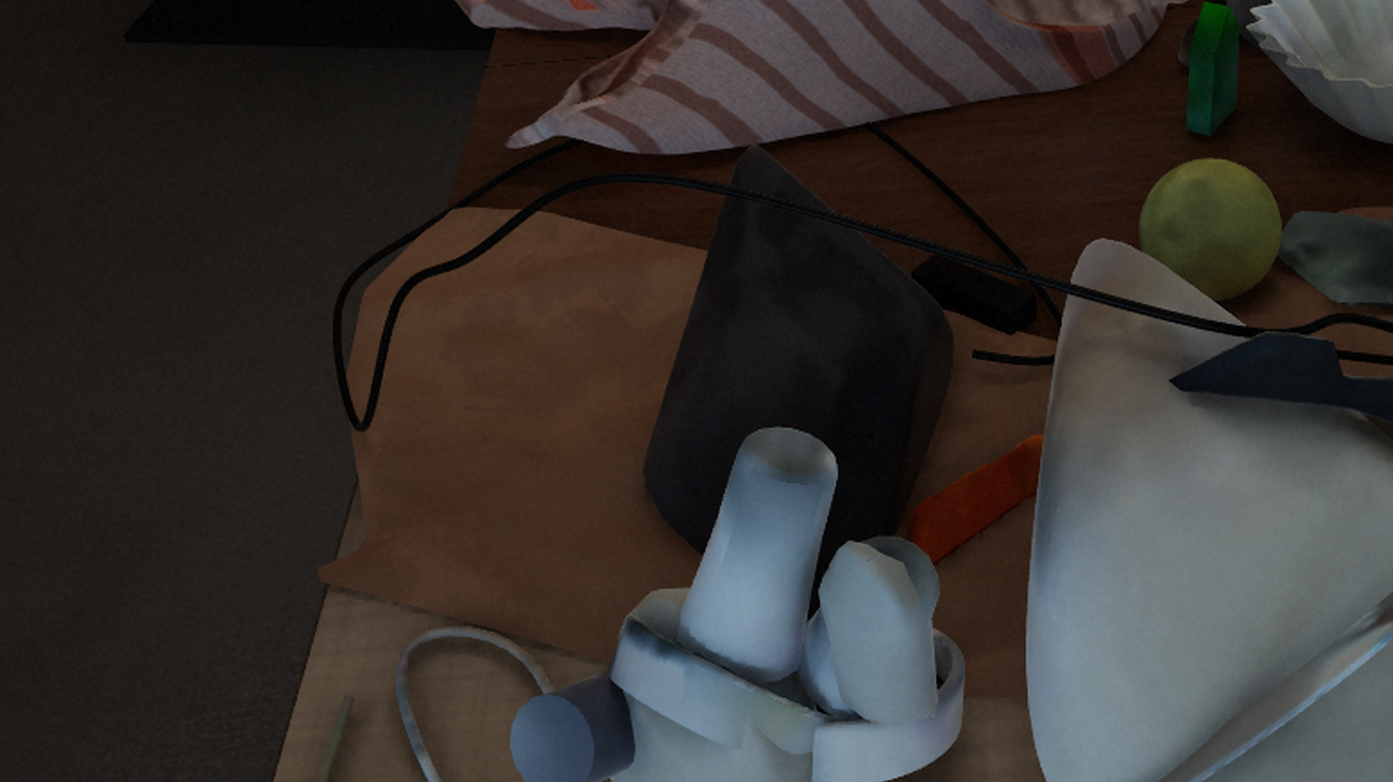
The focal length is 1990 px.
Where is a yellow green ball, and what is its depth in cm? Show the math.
Location: (1191, 203)
Edge pixels: (1156, 183), (1272, 263)
Span in pixels = √((1272 - 1156)² + (263 - 183)²) = 141 px
Actual span ≈ 6.3 cm
Depth = focal length · actual span / span in pixels = 1990 · 6.3 / 141 = 88.9 cm
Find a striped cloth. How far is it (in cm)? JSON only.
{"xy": [935, 2], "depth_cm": 105.3}
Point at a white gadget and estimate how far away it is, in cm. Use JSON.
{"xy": [917, 684], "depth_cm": 64.1}
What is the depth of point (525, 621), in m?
0.775
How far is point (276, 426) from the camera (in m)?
2.152
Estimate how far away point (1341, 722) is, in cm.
63.7
